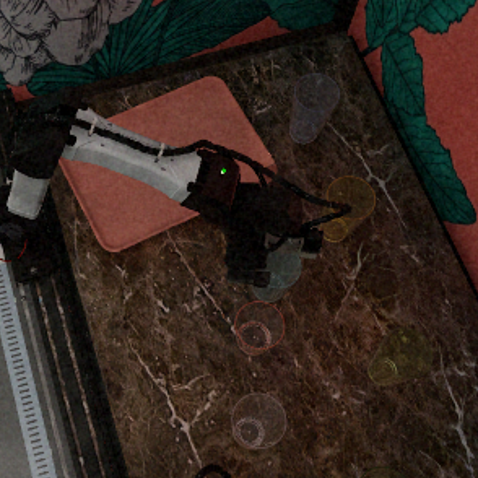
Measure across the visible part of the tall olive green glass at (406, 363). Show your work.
Actual size ≈ 8.3 cm
Edges: (377, 346), (424, 374)
Size in pixels = √((424 − 377)² + (374 − 346)²) = 55 px
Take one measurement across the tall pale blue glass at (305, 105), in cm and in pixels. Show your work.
Actual size ≈ 7.2 cm
Edges: (292, 99), (328, 117)
Size in pixels = √((328 − 292)² + (117 − 99)²) = 40 px
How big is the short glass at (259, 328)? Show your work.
Actual size ≈ 9.1 cm
Edges: (259, 301), (259, 354)
Size in pixels = 354 − 301 = 53 px
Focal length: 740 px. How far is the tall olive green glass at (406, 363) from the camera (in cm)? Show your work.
Depth = focal length × actual size ÷ size in pixels = 740 × 8.3 ÷ 55 = 111.7 cm
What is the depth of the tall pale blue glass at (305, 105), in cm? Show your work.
Depth = focal length × actual size ÷ size in pixels = 740 × 7.2 ÷ 40 = 133.2 cm
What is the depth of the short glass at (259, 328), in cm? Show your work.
Depth = focal length × actual size ÷ size in pixels = 740 × 9.1 ÷ 53 = 127.1 cm
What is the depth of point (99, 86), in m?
1.567
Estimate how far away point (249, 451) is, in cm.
124.2
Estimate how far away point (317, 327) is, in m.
1.320
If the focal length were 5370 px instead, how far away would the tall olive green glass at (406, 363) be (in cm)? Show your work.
Depth = focal length × actual size ÷ size in pixels = 5370 × 8.3 ÷ 55 = 810.4 cm
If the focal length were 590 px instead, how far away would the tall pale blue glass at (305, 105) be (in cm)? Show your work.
Depth = focal length × actual size ÷ size in pixels = 590 × 7.2 ÷ 40 = 106.2 cm
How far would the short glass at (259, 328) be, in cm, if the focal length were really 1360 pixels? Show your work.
Depth = focal length × actual size ÷ size in pixels = 1360 × 9.1 ÷ 53 = 233.5 cm
